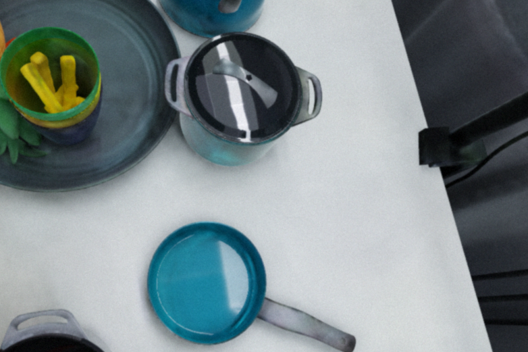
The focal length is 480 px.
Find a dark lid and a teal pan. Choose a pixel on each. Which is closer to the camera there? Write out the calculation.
Dark lid: pixel (242, 76), depth ≈ 42.7 cm
Teal pan: pixel (200, 274), depth ≈ 47.7 cm
Compare the depths: 42.7 < 47.7
Closer: dark lid
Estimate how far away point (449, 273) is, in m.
0.52
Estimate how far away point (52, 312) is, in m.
0.37
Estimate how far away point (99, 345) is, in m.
0.39
